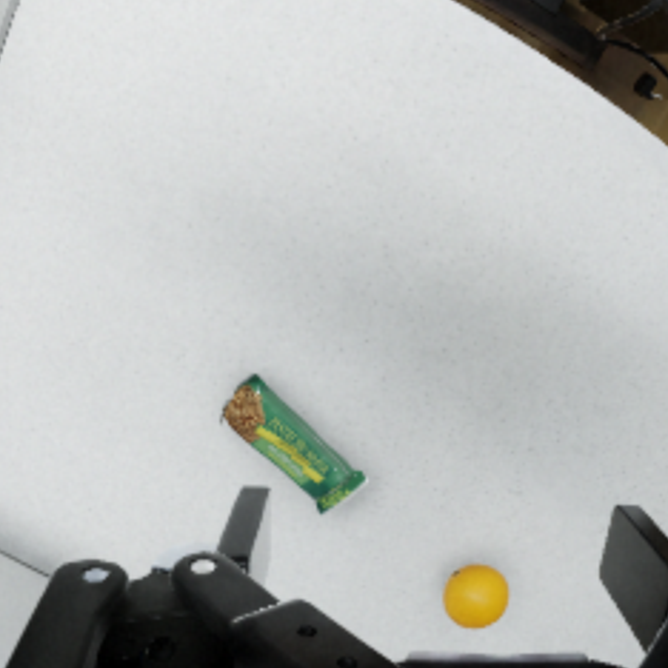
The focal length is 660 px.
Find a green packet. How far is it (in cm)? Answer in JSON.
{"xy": [261, 429], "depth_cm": 49.7}
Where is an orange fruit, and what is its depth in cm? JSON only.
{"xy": [486, 592], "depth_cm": 53.5}
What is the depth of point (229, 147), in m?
0.413
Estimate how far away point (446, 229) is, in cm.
42.9
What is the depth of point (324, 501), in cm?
53.7
